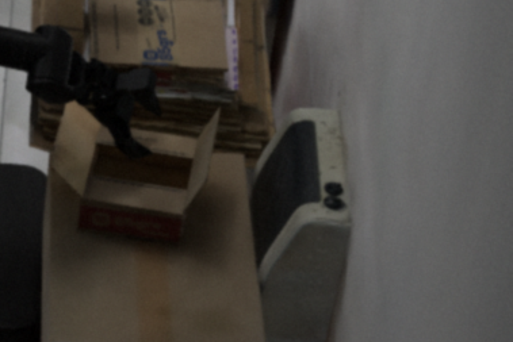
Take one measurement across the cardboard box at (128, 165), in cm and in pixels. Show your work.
Real span ≈ 30.6 cm
Opposite edges: (51, 153), (208, 178)
Span in the image = √((208 − 51)² + (178 − 153)²) = 159 px
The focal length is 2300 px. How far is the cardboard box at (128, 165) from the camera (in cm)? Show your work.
Depth = focal length × real span ÷ span in the image = 2300 × 30.6 ÷ 159 = 442.6 cm
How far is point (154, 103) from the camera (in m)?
4.527
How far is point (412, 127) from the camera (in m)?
3.715
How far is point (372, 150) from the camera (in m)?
4.094
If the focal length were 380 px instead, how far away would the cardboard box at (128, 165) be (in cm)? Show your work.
Depth = focal length × real span ÷ span in the image = 380 × 30.6 ÷ 159 = 73.1 cm
